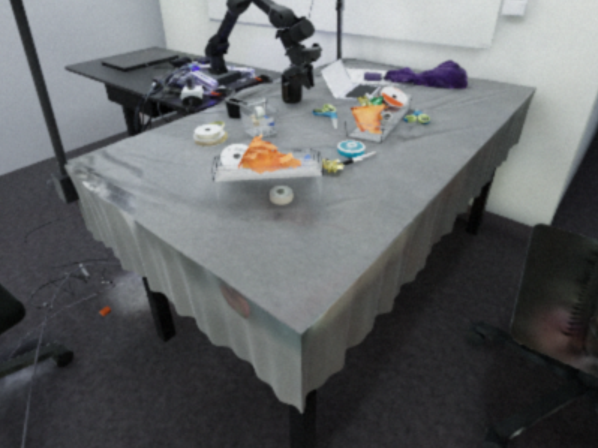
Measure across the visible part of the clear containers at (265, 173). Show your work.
Real span ≈ 25.0 cm
Edges: (213, 177), (323, 170)
Span in pixels = sqrt((323 - 213)^2 + (177 - 170)^2) = 110 px
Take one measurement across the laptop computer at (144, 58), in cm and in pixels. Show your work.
Real span ≈ 34.2 cm
Edges: (110, 67), (170, 53)
Span in pixels = sqrt((170 - 110)^2 + (67 - 53)^2) = 62 px
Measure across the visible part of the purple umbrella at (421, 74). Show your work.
Real span ≈ 40.8 cm
Edges: (364, 74), (467, 74)
Span in pixels = 467 - 364 = 103 px
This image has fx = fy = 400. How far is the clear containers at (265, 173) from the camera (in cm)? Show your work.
Depth = focal length * real span / span in pixels = 400 * 25.0 / 110 = 90.9 cm
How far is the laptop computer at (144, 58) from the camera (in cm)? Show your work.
Depth = focal length * real span / span in pixels = 400 * 34.2 / 62 = 220.6 cm
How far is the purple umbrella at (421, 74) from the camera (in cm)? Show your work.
Depth = focal length * real span / span in pixels = 400 * 40.8 / 103 = 158.4 cm
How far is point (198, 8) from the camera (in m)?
2.820
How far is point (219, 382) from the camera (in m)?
1.317
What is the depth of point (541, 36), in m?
1.524
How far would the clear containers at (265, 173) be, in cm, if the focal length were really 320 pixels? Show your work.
Depth = focal length * real span / span in pixels = 320 * 25.0 / 110 = 72.7 cm
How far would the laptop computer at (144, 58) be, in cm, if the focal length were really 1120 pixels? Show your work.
Depth = focal length * real span / span in pixels = 1120 * 34.2 / 62 = 617.8 cm
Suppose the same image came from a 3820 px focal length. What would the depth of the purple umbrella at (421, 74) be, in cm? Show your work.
Depth = focal length * real span / span in pixels = 3820 * 40.8 / 103 = 1513.2 cm
